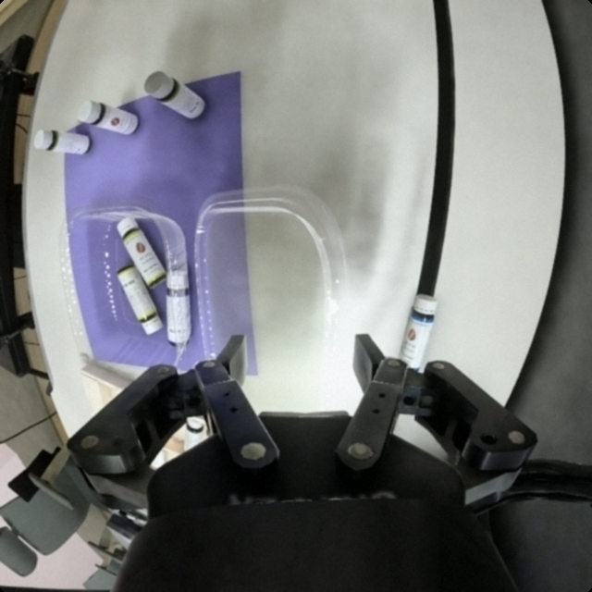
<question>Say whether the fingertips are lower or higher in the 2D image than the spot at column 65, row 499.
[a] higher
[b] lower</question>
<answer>a</answer>
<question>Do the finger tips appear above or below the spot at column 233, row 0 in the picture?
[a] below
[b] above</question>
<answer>a</answer>
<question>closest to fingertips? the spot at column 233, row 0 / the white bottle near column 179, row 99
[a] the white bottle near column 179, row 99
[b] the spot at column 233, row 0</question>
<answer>a</answer>
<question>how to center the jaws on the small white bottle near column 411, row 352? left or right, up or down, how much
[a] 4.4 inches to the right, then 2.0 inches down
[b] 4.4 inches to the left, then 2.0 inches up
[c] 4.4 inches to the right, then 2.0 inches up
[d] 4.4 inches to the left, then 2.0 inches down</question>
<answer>a</answer>
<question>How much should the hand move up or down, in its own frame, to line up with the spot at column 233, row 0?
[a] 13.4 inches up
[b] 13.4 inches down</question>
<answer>a</answer>
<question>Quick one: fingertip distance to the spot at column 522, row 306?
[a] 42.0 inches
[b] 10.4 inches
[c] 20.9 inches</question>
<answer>b</answer>
